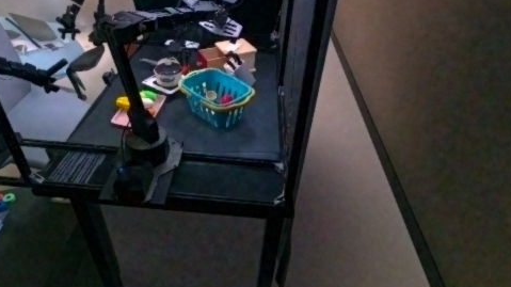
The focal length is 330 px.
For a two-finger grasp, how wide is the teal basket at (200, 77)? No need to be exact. 0.3m
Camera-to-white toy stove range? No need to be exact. 1.4m
